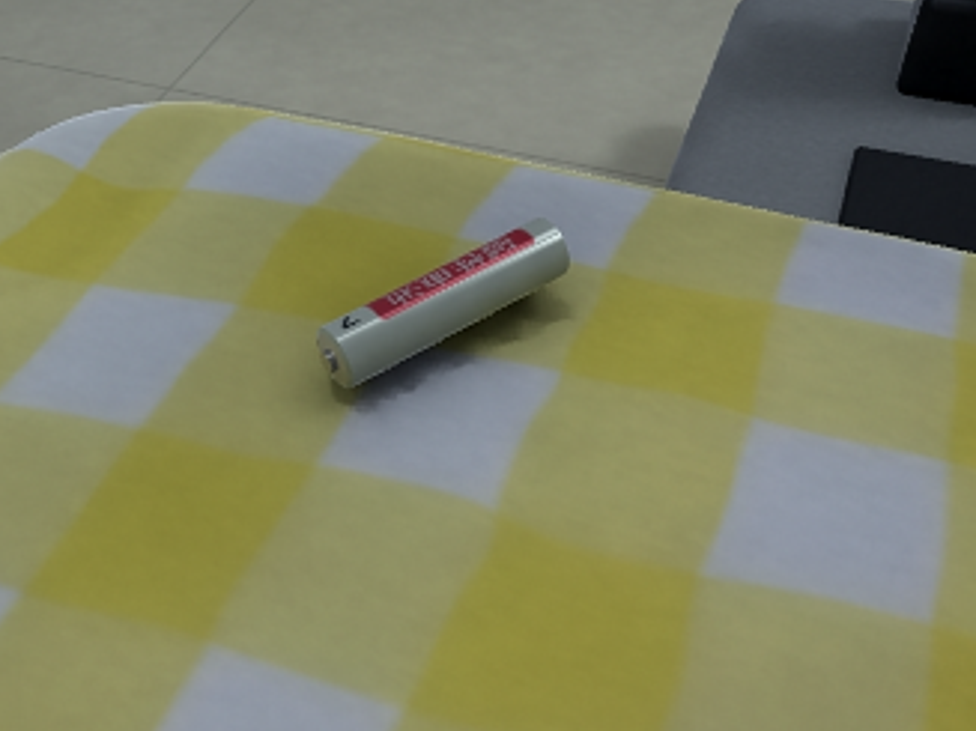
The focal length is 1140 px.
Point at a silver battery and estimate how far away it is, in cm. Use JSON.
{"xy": [458, 284], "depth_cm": 17.7}
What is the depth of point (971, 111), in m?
0.93
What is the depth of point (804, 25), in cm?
103.4
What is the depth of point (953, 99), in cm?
94.0
